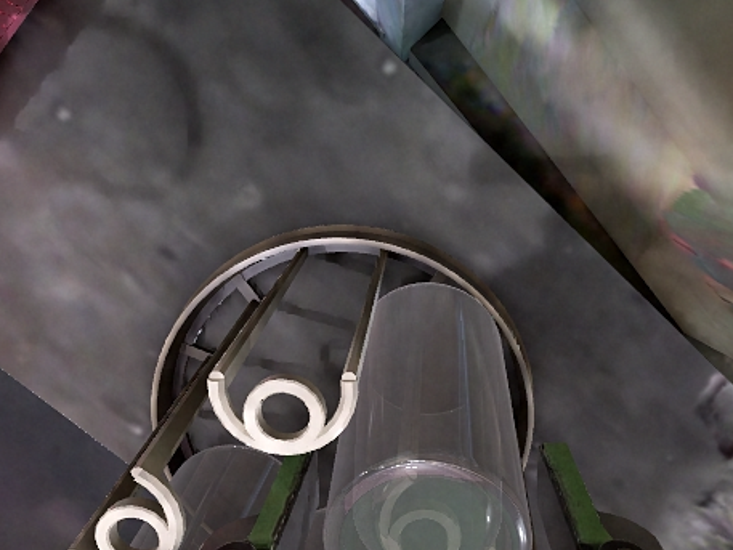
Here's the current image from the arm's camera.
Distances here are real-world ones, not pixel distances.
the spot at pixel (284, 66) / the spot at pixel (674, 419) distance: 11.7 inches
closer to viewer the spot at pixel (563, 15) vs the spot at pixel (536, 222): the spot at pixel (536, 222)
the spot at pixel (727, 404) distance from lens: 9.9 inches
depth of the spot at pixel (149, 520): 5.0 inches
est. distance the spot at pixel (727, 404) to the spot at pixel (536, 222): 6.4 inches
